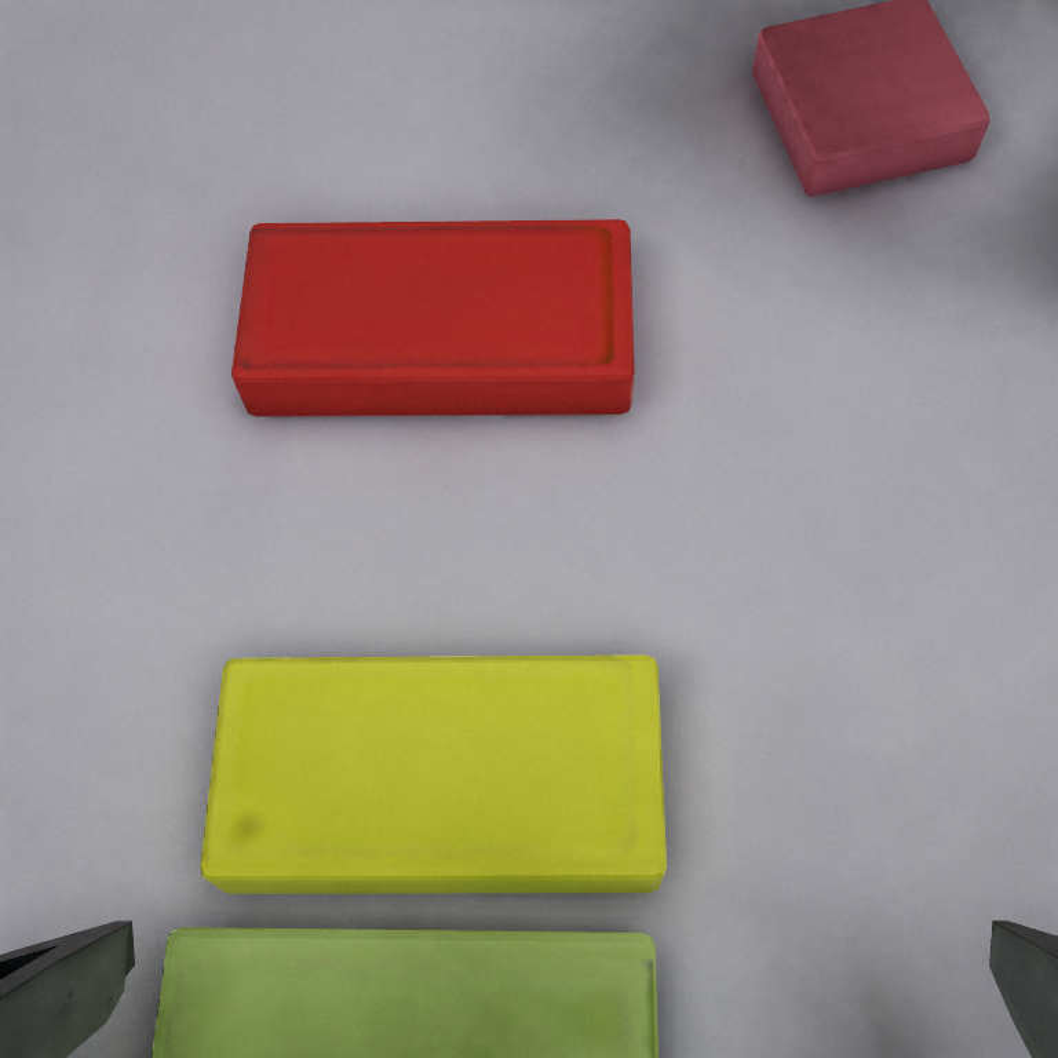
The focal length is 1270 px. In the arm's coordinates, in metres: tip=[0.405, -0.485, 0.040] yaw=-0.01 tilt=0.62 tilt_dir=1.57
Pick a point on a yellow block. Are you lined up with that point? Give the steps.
Yellow block: pixel (520, 752)
Going straight down, the gripper lands at: (562, 992)
Gap right in the image ≈ -0.005 m
Gap up in the image ≈ 0.030 m
Image right, in the arm's axes = (cos(yaw), sin(yaw)) = (cos(-0.01), sin(-0.01)) = (1.000, -0.010)
Image up, in the arm's axes = (-sin(yaw), cos(yaw)) = (0.010, 1.000)
Move = gap right * image right + gap up * image up = -0.005 * (1.000, -0.010) + 0.030 * (0.010, 1.000) = (-0.005, 0.030) m
Target = tip + move = (0.405, -0.485) + (-0.005, 0.030) = (0.400, -0.455) m
Distance to move = sqrt((-0.005)^2 + 0.030^2) = 0.030 m
Lined up (within 0.02 m)? 0.030 >= 0.02, so no
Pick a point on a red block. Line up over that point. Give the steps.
Red block: pixel (482, 280)
Going straight down, the gripper lands at: (562, 992)
Gap right in the image ≈ -0.012 m
Gap up in the image ≈ 0.107 m
Image right, in the arm's axes = (cos(yaw), sin(yaw)) = (cos(-0.01), sin(-0.01)) = (1.000, -0.010)
Image up, in the arm's axes = (-sin(yaw), cos(yaw)) = (0.010, 1.000)
Move = gap right * image right + gap up * image up = -0.012 * (1.000, -0.010) + 0.107 * (0.010, 1.000) = (-0.011, 0.107) m
Target = tip + move = (0.405, -0.485) + (-0.011, 0.107) = (0.394, -0.378) m
Distance to move = sqrt((-0.011)^2 + 0.107^2) = 0.108 m
Lined up before moving (within 0.02 m)? 0.108 >= 0.02, so no
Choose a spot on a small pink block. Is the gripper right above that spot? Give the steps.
Small pink block: pixel (852, 69)
Going straight down, the gripper lands at: (562, 992)
Gap right in the image ≈ 0.050 m
Gap up in the image ≈ 0.152 m
Image right, in the arm's axes = (cos(yaw), sin(yaw)) = (cos(-0.01), sin(-0.01)) = (1.000, -0.010)
Image up, in the arm's axes = (-sin(yaw), cos(yaw)) = (0.010, 1.000)
Move = gap right * image right + gap up * image up = 0.050 * (1.000, -0.010) + 0.152 * (0.010, 1.000) = (0.052, 0.151) m
Target = tip + move = (0.405, -0.485) + (0.052, 0.151) = (0.457, -0.334) m
Distance to move = sqrt(0.052^2 + 0.151^2) = 0.160 m
Lined up (within 0.02 m)? 0.160 >= 0.02, so no
